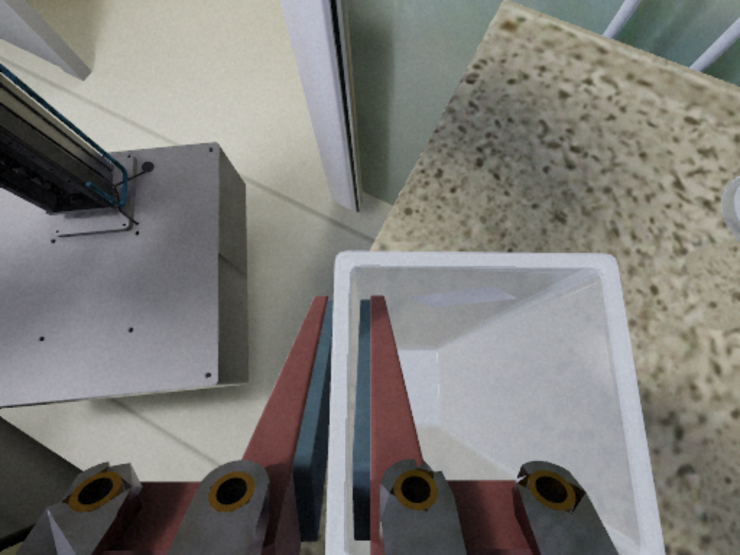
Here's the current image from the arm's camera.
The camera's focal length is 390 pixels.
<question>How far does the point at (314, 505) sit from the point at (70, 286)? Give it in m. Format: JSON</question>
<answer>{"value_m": 1.001}</answer>
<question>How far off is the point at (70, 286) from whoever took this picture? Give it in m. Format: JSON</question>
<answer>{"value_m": 0.836}</answer>
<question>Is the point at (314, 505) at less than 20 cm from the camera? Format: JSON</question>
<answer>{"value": true}</answer>
